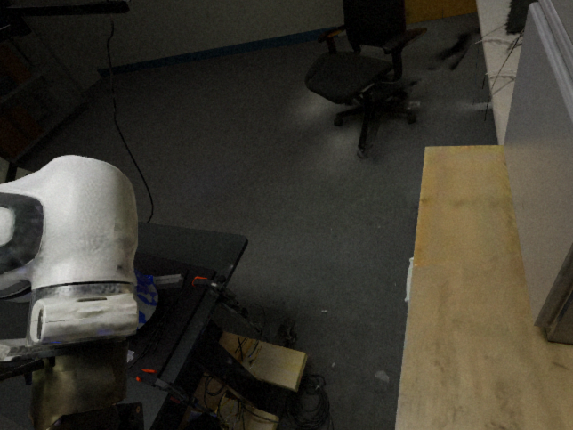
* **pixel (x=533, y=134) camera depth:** 48.4 centimeters.
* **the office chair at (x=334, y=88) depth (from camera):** 195.5 centimeters.
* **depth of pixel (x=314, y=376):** 144.1 centimeters.
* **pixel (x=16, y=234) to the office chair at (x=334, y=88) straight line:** 186.9 centimeters.
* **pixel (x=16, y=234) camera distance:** 30.3 centimeters.
